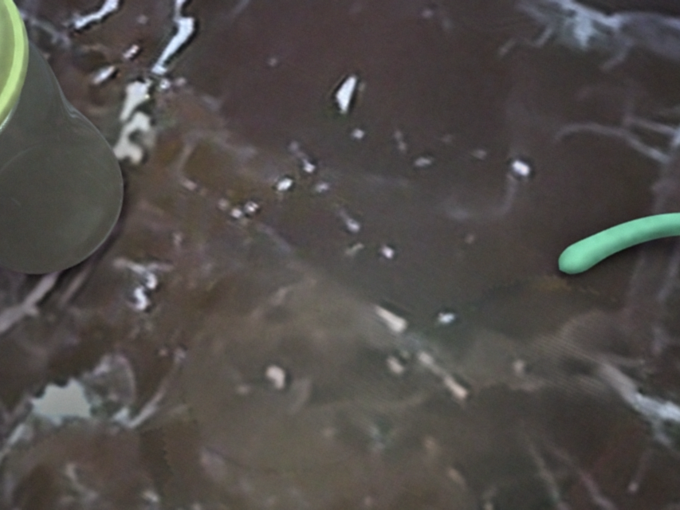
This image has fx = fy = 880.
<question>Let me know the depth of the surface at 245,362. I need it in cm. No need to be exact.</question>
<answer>around 32 centimeters</answer>
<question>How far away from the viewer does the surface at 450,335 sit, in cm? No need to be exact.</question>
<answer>around 32 centimeters</answer>
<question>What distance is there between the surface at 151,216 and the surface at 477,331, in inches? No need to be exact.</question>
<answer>around 5 inches</answer>
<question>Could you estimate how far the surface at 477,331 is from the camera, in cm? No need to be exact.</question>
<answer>around 32 centimeters</answer>
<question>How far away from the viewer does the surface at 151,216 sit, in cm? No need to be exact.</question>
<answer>around 34 centimeters</answer>
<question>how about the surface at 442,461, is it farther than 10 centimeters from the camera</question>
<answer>yes</answer>
